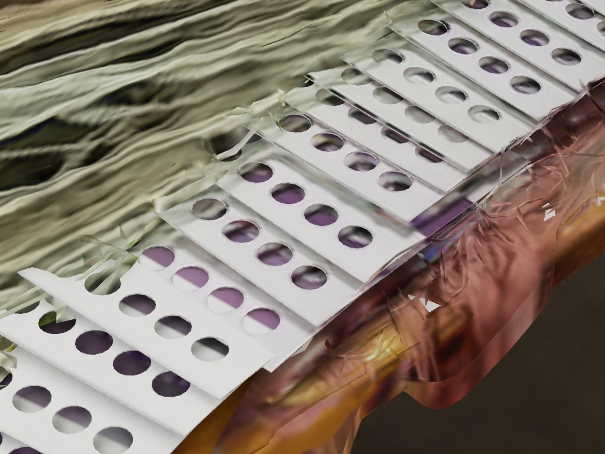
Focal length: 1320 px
How much distance lies between the white thread card at pixel (x=429, y=139) and the spot at (x=216, y=32), point to point?
Options: 0.01 m | 0.04 m | 0.02 m | 0.08 m
Answer: 0.08 m
Camera-wise, the white thread card at pixel (x=429, y=139) or the spot at (x=135, y=399), which is closer?
Options: the spot at (x=135, y=399) | the white thread card at pixel (x=429, y=139)
Answer: the spot at (x=135, y=399)
Depth comparison between the spot at (x=44, y=439) and the spot at (x=450, y=249): which is farther?
Options: the spot at (x=44, y=439) | the spot at (x=450, y=249)
Answer: the spot at (x=450, y=249)
Distance of the brownish-orange threads at pixel (x=513, y=264) from the lens?
Options: 0.40 m | 0.62 m
Answer: 0.40 m
Give me the direct distance from the spot at (x=450, y=249) to the brownish-orange threads at pixel (x=513, y=264).
Answer: 0.02 m.
distance camera the spot at (x=331, y=383)
Options: 0.22 m | 0.37 m
Answer: 0.37 m
How far away from the viewer does the spot at (x=366, y=210) sit?
Options: 0.40 m | 0.09 m | 0.18 m
Answer: 0.40 m
